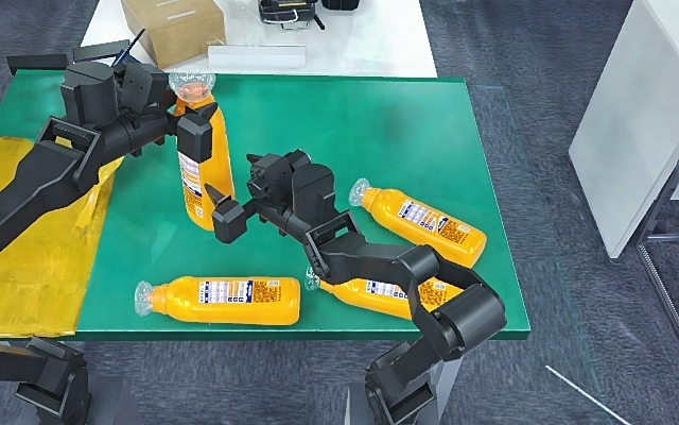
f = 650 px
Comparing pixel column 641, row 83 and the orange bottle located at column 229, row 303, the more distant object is pixel column 641, row 83.
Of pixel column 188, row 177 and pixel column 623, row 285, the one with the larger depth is pixel column 623, row 285.
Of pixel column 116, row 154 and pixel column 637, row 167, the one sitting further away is pixel column 637, row 167.
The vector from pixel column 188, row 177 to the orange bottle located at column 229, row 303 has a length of 0.9 ft.
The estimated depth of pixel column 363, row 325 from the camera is 4.1 ft.
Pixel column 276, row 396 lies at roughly 6.3 ft from the camera.
